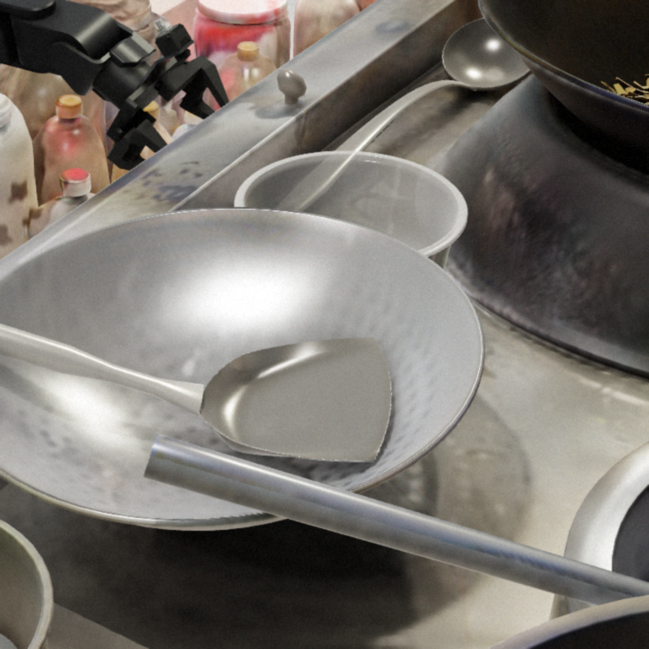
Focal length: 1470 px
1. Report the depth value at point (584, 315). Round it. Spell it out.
ninety-one centimetres
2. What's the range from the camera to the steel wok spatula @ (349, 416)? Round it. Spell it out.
seventy-eight centimetres
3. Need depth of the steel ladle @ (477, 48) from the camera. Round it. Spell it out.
one hundred twenty-seven centimetres
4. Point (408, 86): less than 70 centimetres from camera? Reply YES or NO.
NO
